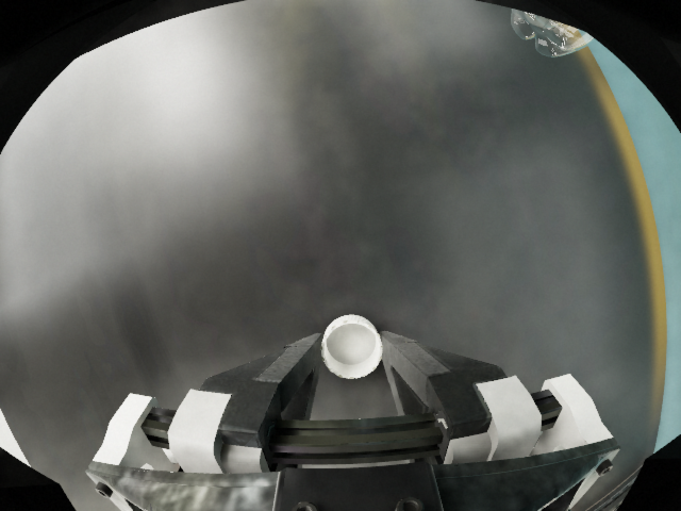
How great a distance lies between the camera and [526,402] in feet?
0.219

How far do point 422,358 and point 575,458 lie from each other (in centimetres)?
6.2

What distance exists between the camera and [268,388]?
0.269 ft

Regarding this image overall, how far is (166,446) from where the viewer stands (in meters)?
0.075

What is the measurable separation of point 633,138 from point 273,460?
315 mm

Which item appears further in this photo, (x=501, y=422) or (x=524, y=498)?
(x=501, y=422)

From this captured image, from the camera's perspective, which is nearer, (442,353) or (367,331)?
(442,353)

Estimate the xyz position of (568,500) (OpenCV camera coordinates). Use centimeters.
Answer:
(5.8, 6.3, 4.7)

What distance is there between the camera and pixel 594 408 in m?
0.065

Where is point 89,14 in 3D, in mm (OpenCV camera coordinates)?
(-14, -13, 9)

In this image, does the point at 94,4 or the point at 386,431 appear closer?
the point at 94,4

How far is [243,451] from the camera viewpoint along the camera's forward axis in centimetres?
6.6

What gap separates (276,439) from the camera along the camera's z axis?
2.90 inches

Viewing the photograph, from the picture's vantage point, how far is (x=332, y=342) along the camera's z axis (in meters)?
0.164

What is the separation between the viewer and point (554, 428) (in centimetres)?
7.3

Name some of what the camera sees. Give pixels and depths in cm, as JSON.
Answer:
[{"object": "white bottle cap", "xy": [342, 352], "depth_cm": 16.4}]

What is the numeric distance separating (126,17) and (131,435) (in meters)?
0.100

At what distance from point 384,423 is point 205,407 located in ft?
0.163
